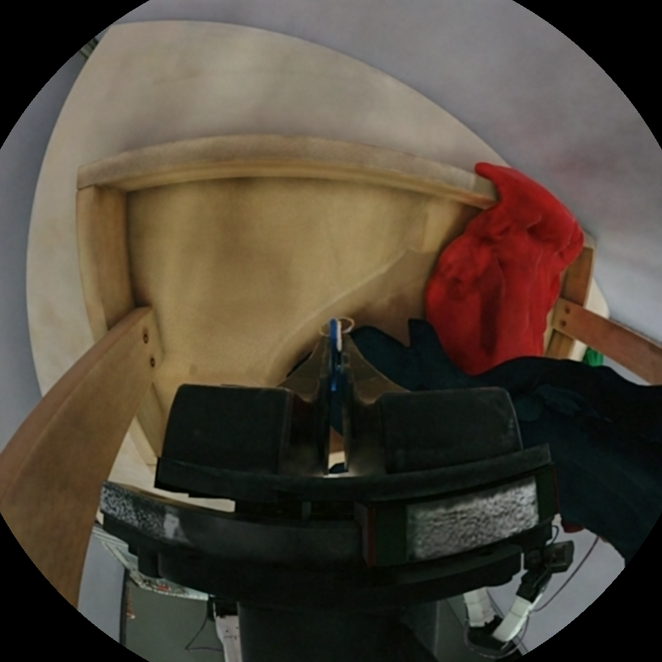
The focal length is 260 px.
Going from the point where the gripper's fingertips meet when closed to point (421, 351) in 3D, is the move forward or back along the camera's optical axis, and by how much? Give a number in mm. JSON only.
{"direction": "forward", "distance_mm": 41}

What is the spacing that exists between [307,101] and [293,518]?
249 millimetres

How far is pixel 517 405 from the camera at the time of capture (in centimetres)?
17.0

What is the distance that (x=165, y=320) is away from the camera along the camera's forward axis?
175mm

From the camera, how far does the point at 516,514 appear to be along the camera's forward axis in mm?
22

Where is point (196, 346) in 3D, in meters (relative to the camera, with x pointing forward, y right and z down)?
(0.190, -0.108, 0.013)

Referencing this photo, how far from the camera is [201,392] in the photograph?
0.03 m

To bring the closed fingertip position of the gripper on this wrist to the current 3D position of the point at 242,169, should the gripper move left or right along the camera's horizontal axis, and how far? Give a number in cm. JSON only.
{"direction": "left", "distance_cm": 5.7}

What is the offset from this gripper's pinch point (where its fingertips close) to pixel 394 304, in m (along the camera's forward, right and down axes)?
(0.081, 0.053, -0.024)

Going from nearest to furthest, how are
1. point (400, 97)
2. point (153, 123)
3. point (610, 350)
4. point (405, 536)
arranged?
point (405, 536) → point (153, 123) → point (400, 97) → point (610, 350)

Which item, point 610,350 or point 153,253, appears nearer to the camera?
point 153,253

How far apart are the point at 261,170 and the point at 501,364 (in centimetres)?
20.8

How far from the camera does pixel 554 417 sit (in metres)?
0.16

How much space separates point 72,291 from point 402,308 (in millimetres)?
302

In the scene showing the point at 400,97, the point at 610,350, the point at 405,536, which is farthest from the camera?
the point at 610,350

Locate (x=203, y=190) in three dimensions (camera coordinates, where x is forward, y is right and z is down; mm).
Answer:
(149, -89, -99)

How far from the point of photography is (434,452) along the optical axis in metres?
0.03

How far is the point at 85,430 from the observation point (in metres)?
0.07

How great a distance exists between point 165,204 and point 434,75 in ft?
0.79

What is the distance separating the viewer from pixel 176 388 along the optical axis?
0.20 m

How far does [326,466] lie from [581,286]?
17.04 inches

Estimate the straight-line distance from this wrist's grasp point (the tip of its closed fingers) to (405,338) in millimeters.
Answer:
119

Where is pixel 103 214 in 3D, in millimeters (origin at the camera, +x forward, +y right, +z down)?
(106, -142, -72)

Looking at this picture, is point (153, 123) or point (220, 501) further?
point (220, 501)

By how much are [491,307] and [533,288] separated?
0.07m

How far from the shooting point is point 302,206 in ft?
0.57

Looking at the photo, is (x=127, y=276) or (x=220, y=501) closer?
(x=127, y=276)
